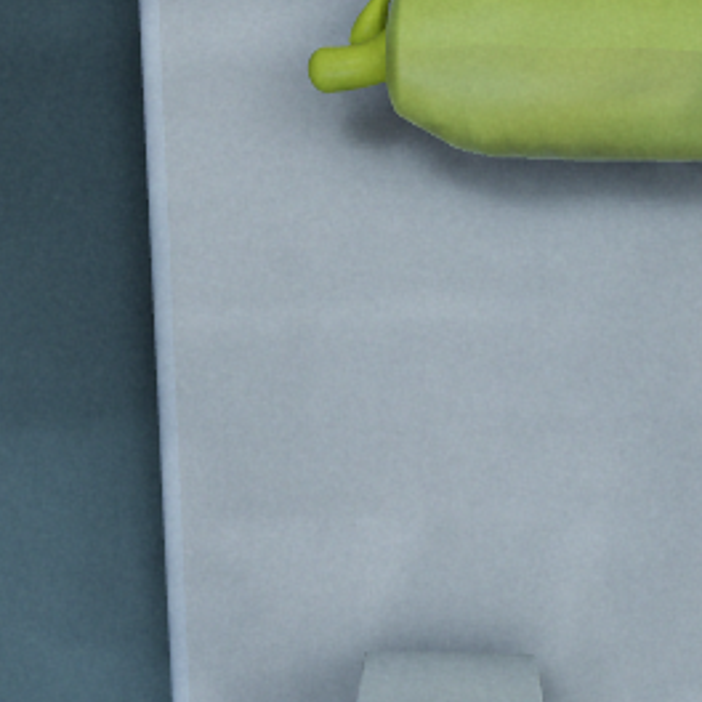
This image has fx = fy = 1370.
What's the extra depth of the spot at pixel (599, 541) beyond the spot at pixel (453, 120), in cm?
2.3 cm
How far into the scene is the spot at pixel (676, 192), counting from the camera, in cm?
16.0 cm
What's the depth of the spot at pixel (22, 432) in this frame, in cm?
17.5 cm
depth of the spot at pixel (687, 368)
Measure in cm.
16.2 cm
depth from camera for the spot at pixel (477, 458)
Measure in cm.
16.6 cm
